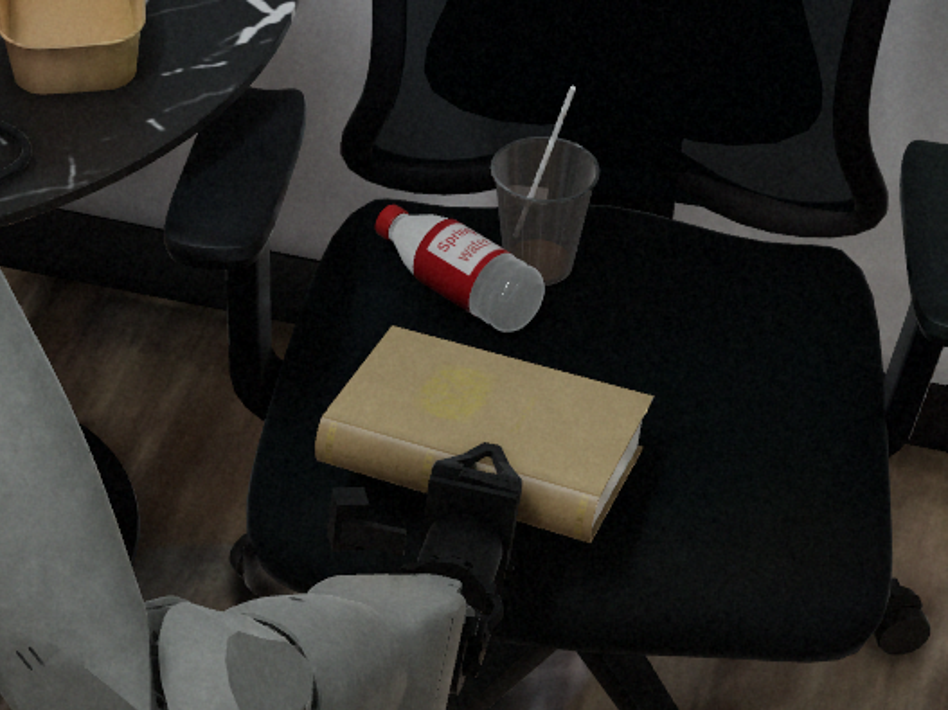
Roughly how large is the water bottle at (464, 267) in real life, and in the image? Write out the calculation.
True size: about 15.8 cm
Endpoints: (392, 222), (537, 312)
Apparent size = sqrt((537 - 392)^2 + (312 - 222)^2) = 171 px
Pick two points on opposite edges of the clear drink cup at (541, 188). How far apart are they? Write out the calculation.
True size: about 8.9 cm
Endpoints: (496, 195), (596, 180)
Apparent size = sqrt((596 - 496)^2 + (195 - 180)^2) = 101 px
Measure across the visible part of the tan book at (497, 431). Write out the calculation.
True size: about 23.4 cm
Endpoints: (344, 386), (629, 471)
Apparent size = sqrt((629 - 344)^2 + (471 - 386)^2) = 297 px
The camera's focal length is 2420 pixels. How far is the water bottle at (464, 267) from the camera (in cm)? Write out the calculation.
Depth = focal length * true size / apparent size = 2420 * 15.8 / 171 = 223.6 cm
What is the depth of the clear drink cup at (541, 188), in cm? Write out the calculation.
Depth = focal length * true size / apparent size = 2420 * 8.9 / 101 = 213.2 cm
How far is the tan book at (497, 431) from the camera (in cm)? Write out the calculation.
Depth = focal length * true size / apparent size = 2420 * 23.4 / 297 = 190.7 cm
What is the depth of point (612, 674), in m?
2.231
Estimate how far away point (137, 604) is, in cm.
120.3
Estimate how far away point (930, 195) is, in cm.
187.8
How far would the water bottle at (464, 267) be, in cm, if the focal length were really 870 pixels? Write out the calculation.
Depth = focal length * true size / apparent size = 870 * 15.8 / 171 = 80.4 cm
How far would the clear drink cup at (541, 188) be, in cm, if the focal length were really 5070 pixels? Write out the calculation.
Depth = focal length * true size / apparent size = 5070 * 8.9 / 101 = 446.8 cm
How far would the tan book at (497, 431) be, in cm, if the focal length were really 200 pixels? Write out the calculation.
Depth = focal length * true size / apparent size = 200 * 23.4 / 297 = 15.8 cm
